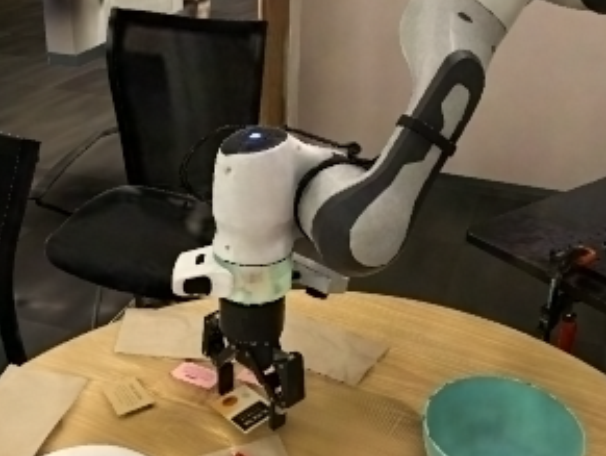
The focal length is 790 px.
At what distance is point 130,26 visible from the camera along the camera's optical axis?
206.0 centimetres

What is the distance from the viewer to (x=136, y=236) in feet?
6.26

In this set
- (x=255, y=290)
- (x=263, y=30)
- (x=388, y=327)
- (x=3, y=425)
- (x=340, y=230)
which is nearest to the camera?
(x=340, y=230)

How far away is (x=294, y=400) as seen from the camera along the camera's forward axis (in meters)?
0.90

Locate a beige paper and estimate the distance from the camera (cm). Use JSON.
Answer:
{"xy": [13, 400], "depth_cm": 97.1}

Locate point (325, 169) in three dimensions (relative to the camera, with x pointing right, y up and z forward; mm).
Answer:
(24, 62, 837)

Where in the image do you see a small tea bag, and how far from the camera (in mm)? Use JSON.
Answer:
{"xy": [253, 409], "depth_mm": 966}

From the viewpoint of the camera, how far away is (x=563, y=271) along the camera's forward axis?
113.8 cm

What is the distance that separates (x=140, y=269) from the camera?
178.4cm

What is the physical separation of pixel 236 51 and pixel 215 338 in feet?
4.02

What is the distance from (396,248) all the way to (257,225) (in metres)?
0.15

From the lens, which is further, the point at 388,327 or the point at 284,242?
the point at 388,327

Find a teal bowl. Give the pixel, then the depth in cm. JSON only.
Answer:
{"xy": [542, 450], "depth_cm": 89.9}

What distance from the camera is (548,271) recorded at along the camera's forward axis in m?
1.13

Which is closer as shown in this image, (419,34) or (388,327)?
(419,34)

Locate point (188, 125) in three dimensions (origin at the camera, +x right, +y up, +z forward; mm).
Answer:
(-303, 271, 2096)

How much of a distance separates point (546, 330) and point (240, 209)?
0.58m

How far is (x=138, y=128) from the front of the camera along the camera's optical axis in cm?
211.2

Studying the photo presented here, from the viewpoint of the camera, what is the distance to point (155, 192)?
2136 millimetres

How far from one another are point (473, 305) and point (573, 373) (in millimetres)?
1527
